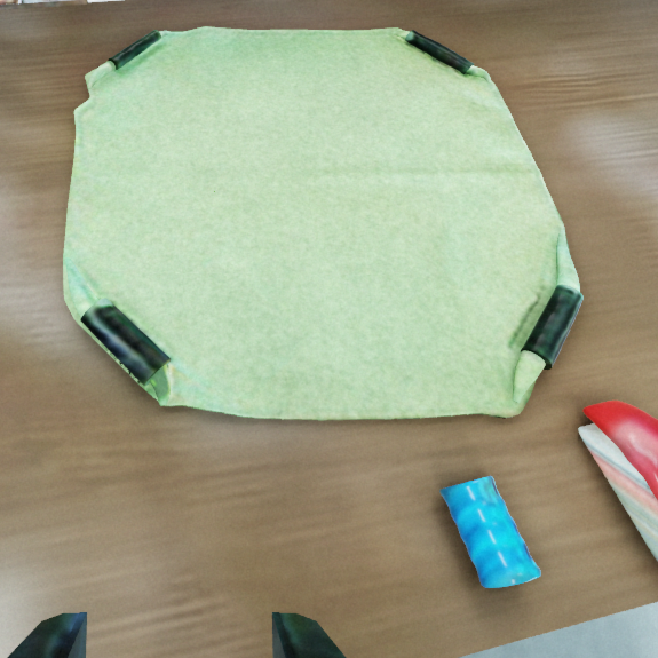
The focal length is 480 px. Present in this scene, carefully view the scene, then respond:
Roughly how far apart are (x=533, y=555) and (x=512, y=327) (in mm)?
104

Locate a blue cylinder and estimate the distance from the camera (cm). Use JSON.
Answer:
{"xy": [486, 524], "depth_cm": 23.1}

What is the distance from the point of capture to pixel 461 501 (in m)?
0.235

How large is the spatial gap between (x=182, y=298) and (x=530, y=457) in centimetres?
18.0

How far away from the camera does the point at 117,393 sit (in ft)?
0.729

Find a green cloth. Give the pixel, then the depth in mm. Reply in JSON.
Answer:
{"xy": [267, 160], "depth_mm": 301}

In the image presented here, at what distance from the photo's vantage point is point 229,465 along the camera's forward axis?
0.227 meters

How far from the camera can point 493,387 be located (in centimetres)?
27.9

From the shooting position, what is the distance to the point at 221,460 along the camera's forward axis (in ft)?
0.745

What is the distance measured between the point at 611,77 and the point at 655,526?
334 millimetres

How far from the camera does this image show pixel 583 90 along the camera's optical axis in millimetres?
410

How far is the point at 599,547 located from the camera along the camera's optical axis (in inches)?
10.43

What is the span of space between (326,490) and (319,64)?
297 millimetres

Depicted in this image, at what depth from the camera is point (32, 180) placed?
25.0 cm

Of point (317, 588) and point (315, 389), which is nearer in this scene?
point (317, 588)

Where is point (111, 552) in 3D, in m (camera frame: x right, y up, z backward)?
(-0.096, -0.090, -0.200)

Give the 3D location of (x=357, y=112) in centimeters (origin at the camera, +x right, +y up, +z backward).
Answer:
(1.1, 15.8, -33.9)
